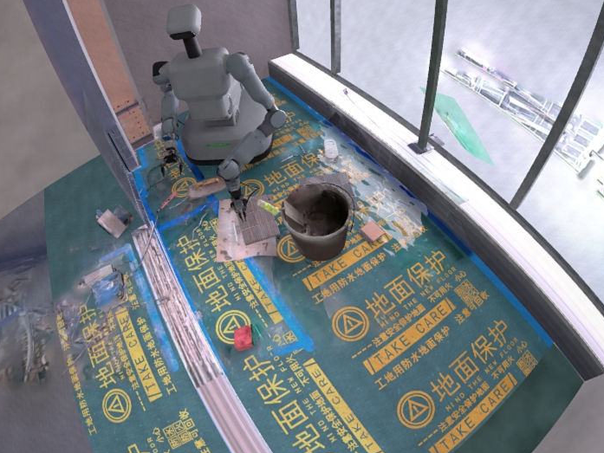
Operator: The point at x=215, y=122 is how far from the camera in feet? Tell me briefly.
Robot: About 6.2 ft from the camera.
Operator: Straight-line distance, the flat pinkish-beige board seen at x=228, y=253 to the dark door seen at x=94, y=133 in feet? Tell me briefly.
Robot: Just about 3.1 ft.
Operator: Which is the far one, the sliding door track seen at x=239, y=443 or the flat pinkish-beige board seen at x=228, y=253? Tell me briefly.
Robot: The flat pinkish-beige board is the farther one.
Operator: Camera-to-point at x=125, y=288 range in feet? Tell me briefly.
Robot: It's 5.2 ft away.
Operator: depth from camera for the dark door seen at x=94, y=133
Use feet. Tell me briefly.
Robot: 4.5 ft or so.
Operator: Could you tell me how far apart the mortar bucket seen at x=312, y=201 and the small red block seen at x=240, y=336 really are in feet? Tell me briefly.
Robot: I get 2.5 ft.
